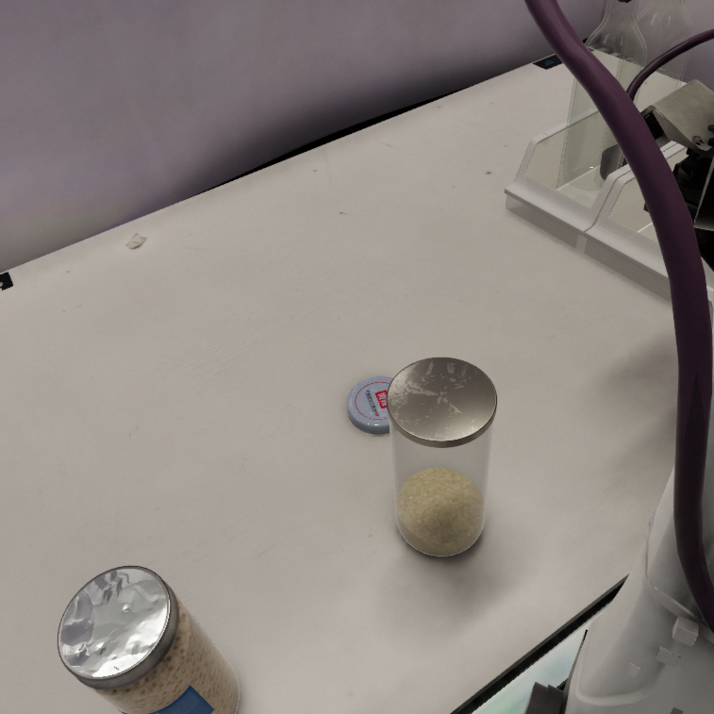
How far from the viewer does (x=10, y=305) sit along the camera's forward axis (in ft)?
2.45

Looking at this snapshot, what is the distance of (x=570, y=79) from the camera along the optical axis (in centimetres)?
100.9

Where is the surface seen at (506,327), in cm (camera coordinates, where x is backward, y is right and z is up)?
(-64.7, 15.4, 3.0)

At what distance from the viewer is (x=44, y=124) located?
74.0cm

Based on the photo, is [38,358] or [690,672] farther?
[38,358]

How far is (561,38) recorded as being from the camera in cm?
14.0

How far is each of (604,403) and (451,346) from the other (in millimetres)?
154

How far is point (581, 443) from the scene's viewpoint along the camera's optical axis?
0.54m

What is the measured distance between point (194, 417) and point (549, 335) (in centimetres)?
36.1

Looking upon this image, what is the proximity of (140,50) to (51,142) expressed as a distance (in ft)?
0.50

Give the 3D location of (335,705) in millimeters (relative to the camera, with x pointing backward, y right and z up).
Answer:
(-422, -15, -234)

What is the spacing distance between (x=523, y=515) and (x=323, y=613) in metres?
0.17

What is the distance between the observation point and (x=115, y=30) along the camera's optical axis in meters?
0.72

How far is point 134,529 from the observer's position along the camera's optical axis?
1.727 ft

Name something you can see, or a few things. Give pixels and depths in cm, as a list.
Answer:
- silver capped condiment bottle (436, 516): 43.7 cm

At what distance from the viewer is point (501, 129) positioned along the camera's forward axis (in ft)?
3.02

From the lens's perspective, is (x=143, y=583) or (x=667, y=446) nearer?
(x=143, y=583)
